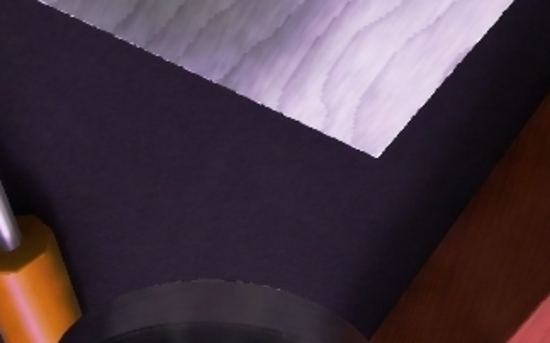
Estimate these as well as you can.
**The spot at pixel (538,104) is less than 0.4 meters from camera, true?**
Yes

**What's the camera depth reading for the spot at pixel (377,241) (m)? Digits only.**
0.23

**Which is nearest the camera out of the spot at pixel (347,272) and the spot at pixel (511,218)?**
spot at pixel (511,218)

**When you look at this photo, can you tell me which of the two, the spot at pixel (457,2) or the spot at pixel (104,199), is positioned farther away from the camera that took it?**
spot at pixel (104,199)

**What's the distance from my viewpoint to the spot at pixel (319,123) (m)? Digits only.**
0.14

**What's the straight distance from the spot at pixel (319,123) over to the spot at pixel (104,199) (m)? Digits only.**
0.10

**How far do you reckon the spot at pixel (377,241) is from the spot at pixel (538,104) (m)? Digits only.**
0.05

